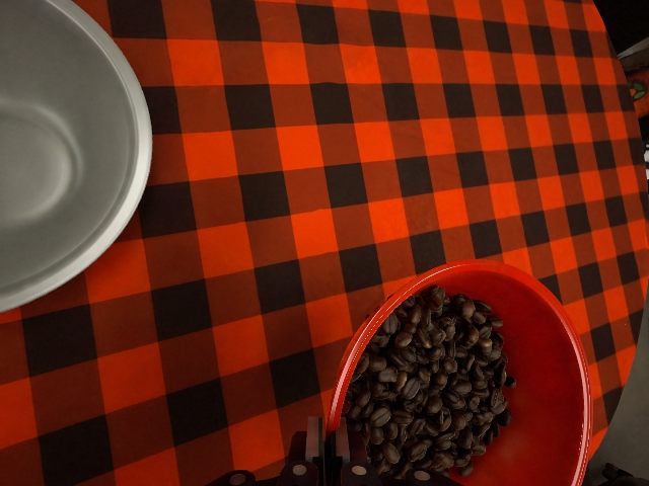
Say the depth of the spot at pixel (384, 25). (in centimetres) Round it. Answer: approx. 37 centimetres
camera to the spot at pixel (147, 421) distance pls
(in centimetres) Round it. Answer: approx. 26 centimetres
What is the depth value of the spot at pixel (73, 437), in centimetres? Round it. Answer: approx. 24 centimetres
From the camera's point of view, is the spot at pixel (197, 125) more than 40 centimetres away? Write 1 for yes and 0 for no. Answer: 0
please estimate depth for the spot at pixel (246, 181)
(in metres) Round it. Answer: approx. 0.30 metres
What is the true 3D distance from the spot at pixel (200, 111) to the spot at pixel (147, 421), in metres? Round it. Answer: approx. 0.25 metres
